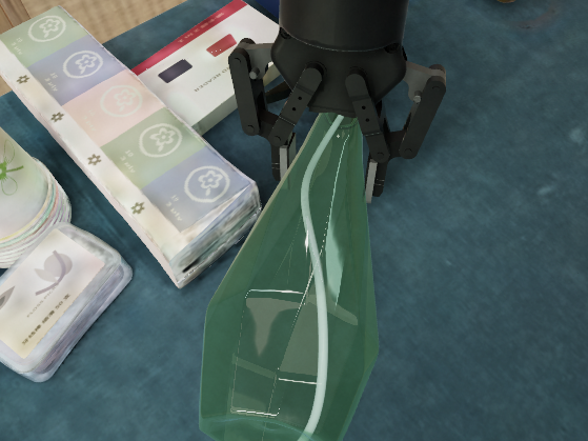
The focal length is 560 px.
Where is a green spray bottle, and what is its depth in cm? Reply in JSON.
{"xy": [286, 371], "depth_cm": 25.9}
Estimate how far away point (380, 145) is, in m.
0.36
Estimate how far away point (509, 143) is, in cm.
46.1
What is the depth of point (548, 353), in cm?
36.8
